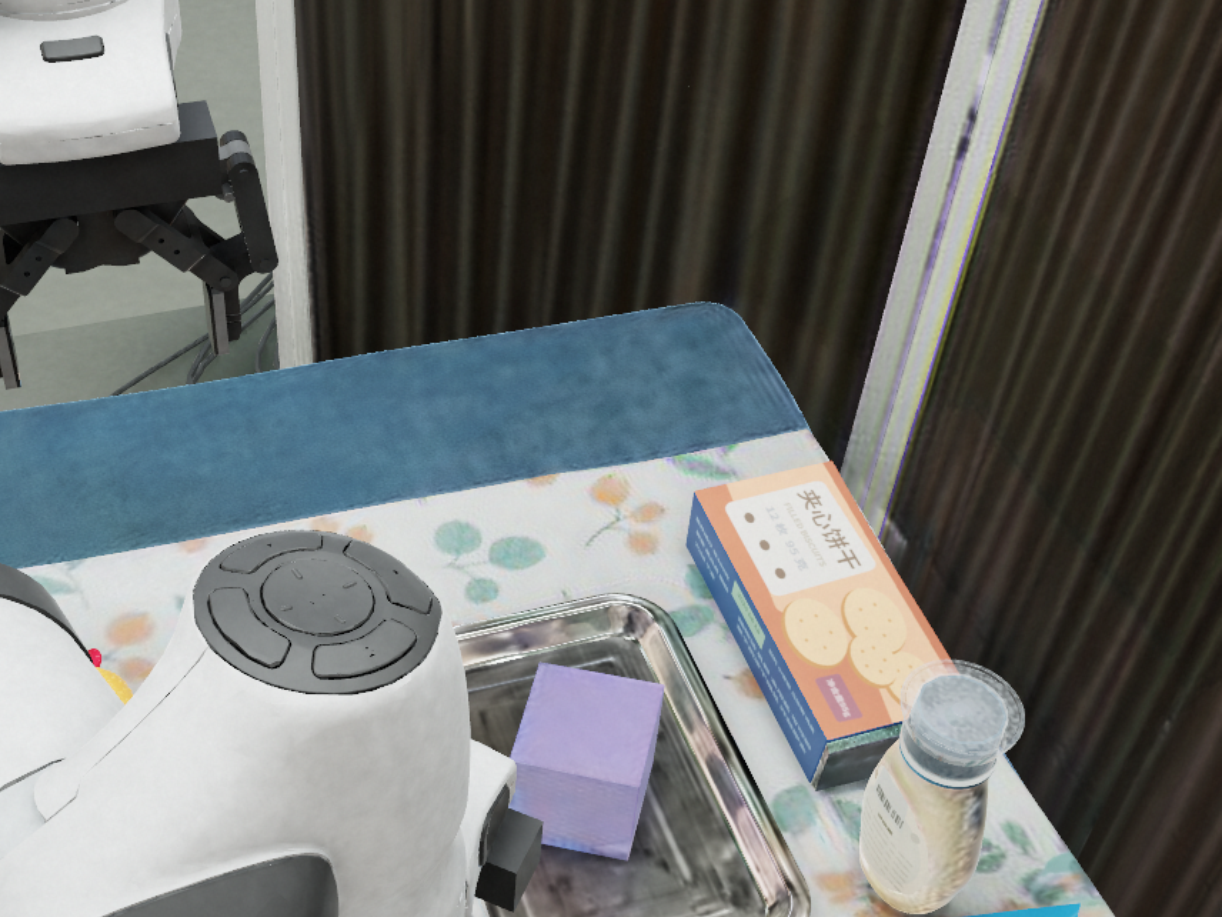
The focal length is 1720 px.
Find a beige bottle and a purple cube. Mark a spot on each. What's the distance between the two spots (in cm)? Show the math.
Beige bottle: at (942, 847), depth: about 86.0 cm
Purple cube: at (597, 762), depth: about 89.5 cm
Gap in the image plane: about 17.4 cm
Depth gap = 89.5 - 86.0 = 3.5 cm
Total distance = sqrt(gap in the image plane^2 + depth gap^2) = sqrt(17.4^2 + 3.5^2) = 17.7 cm
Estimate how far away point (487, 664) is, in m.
1.031
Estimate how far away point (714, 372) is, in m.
1.242
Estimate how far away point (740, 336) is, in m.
1.273
